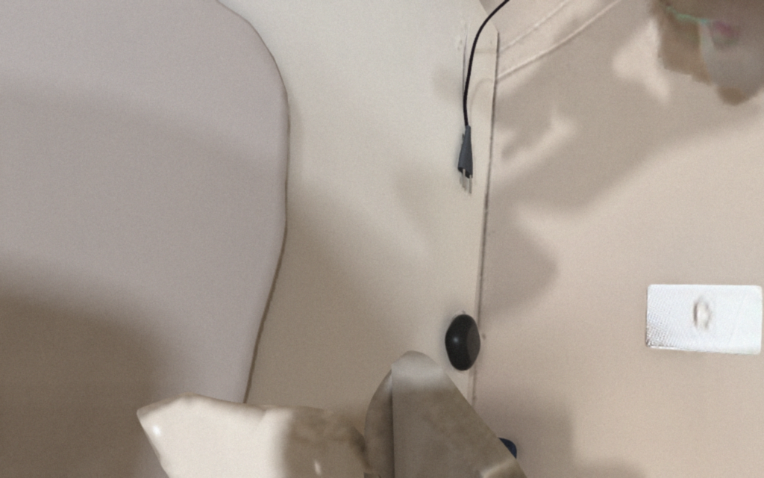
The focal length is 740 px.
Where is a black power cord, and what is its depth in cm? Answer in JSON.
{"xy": [465, 163], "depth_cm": 85.3}
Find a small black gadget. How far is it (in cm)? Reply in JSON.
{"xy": [463, 327], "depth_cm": 79.0}
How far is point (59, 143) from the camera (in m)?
0.365
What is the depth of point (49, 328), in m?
0.355
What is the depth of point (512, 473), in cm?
17.6
